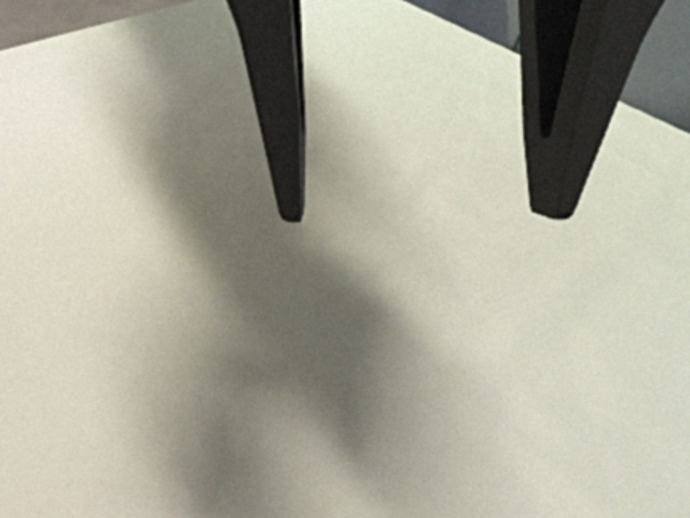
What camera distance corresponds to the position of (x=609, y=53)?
0.087 meters

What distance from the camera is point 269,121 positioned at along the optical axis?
9.0 centimetres

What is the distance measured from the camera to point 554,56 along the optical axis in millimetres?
112

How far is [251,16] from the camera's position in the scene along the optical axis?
0.265 feet

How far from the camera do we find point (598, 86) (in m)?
0.090

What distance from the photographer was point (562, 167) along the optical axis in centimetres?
10.0

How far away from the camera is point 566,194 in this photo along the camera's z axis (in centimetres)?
10.1
